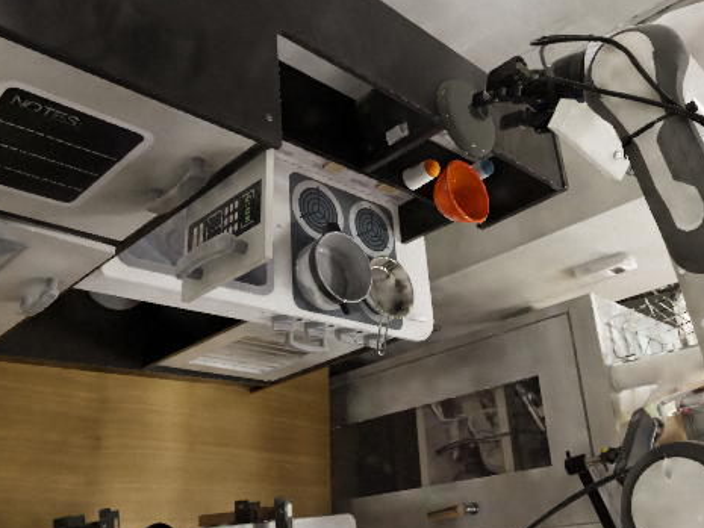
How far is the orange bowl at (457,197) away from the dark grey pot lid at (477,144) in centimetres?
24.4

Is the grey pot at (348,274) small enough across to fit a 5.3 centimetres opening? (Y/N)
N

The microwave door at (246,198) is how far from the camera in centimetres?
67.7

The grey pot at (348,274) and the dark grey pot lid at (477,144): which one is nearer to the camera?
dark grey pot lid

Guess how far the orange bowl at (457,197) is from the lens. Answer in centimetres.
117.4

